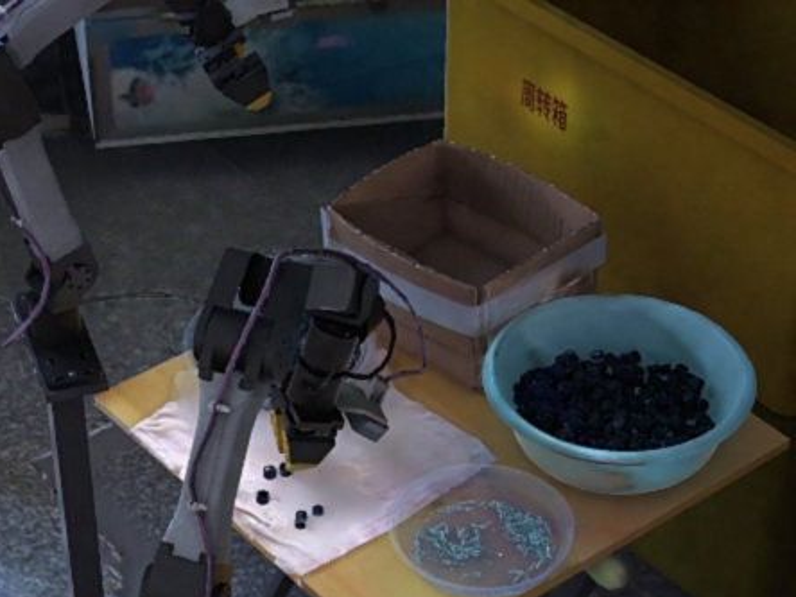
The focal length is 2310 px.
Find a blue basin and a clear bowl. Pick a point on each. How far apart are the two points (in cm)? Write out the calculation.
Blue basin: at (601, 321), depth ≈ 282.6 cm
Clear bowl: at (535, 490), depth ≈ 264.9 cm
Offset across the image ≈ 22.7 cm
Depth offset = 282.6 - 264.9 = 17.7 cm
Distance = √(offset across the image² + depth offset²) = √(22.7² + 17.7²) = 28.8 cm
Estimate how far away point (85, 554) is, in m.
3.14
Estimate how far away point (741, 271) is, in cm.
293.0
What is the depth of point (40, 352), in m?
2.89
